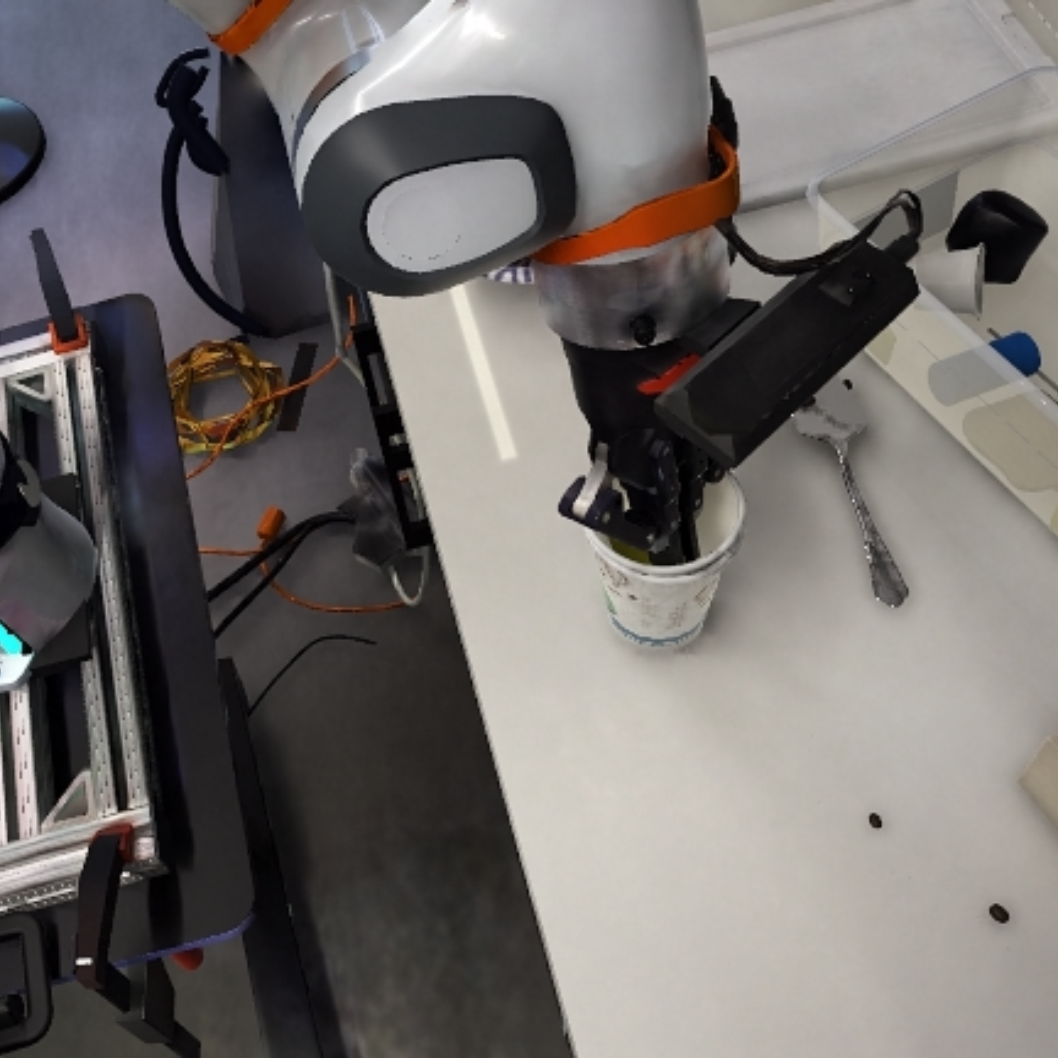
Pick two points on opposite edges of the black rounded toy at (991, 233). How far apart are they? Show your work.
Actual size ≈ 5.8 cm
Endpoints: (959, 213), (1030, 259)
Size in the image = sqrt((1030 - 959)^2 + (259 - 213)^2) = 85 px
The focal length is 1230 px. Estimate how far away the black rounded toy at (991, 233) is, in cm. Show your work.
Depth = focal length * actual size / size in the image = 1230 * 5.8 / 85 = 83.9 cm
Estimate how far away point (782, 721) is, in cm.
73.3
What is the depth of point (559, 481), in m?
0.852
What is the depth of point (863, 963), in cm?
65.4
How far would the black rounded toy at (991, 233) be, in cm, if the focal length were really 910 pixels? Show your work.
Depth = focal length * actual size / size in the image = 910 * 5.8 / 85 = 62.1 cm
